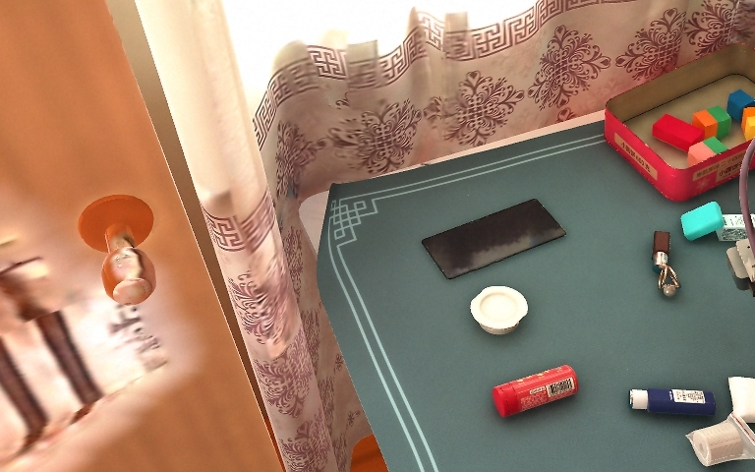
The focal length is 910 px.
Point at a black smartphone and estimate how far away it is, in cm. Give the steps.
Position in the image: (498, 246)
Edge pixels: (433, 260), (552, 216)
Size in the image = sqrt((552 - 433)^2 + (260 - 216)^2) = 127 px
Real size: about 17.7 cm
Distance = focal length * real size / size in the image = 910 * 17.7 / 127 = 126.8 cm
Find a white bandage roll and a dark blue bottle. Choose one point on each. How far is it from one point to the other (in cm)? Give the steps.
White bandage roll: at (730, 431), depth: about 93.6 cm
Dark blue bottle: at (681, 400), depth: about 98.4 cm
Difference across the image: about 4.1 cm
Depth difference = 98.4 - 93.6 = 4.8 cm
Straight-line distance = sqrt(difference across the image^2 + depth difference^2) = sqrt(4.1^2 + 4.8^2) = 6.3 cm
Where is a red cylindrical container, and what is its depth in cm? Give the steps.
Position in the image: (531, 389)
Edge pixels: (517, 396), (575, 376)
Size in the image = sqrt((575 - 517)^2 + (396 - 376)^2) = 61 px
Real size: about 7.1 cm
Distance = focal length * real size / size in the image = 910 * 7.1 / 61 = 105.9 cm
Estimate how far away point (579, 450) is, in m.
0.97
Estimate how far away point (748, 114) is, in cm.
127.9
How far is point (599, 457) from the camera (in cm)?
96.6
